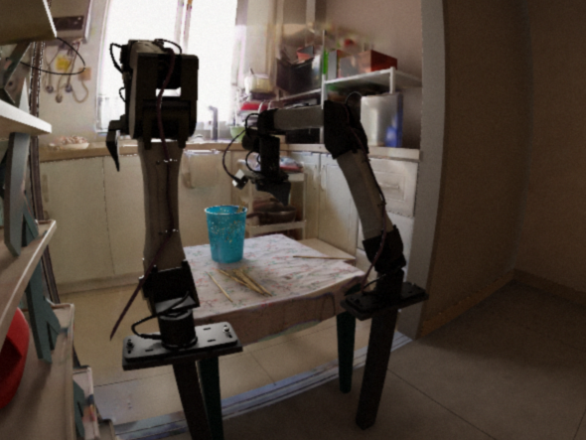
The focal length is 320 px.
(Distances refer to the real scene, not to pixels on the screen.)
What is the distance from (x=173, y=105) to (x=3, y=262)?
0.994 ft

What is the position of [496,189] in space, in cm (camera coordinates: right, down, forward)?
(102.1, -16.0, 137.7)

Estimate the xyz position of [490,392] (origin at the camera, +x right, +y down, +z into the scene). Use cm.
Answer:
(69.1, 60.6, 85.5)

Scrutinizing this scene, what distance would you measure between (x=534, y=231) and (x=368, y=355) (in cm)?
169.5

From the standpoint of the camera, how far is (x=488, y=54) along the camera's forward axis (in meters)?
1.145

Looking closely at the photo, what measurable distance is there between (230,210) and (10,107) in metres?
0.825

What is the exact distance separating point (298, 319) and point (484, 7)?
1.574 metres

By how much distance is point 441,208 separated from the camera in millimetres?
1105

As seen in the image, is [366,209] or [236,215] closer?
[366,209]

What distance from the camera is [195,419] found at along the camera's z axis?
526 mm

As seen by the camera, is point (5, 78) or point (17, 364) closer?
point (17, 364)

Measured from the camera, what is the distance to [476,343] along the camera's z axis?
1163 millimetres

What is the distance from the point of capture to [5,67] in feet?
1.077

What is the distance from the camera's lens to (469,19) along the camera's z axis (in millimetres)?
1029

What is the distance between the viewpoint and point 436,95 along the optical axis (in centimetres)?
102.9

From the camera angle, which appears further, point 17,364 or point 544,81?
point 544,81

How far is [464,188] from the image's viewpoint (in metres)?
1.189

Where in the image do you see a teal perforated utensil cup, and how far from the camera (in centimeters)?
[220, 246], 92.6 centimeters
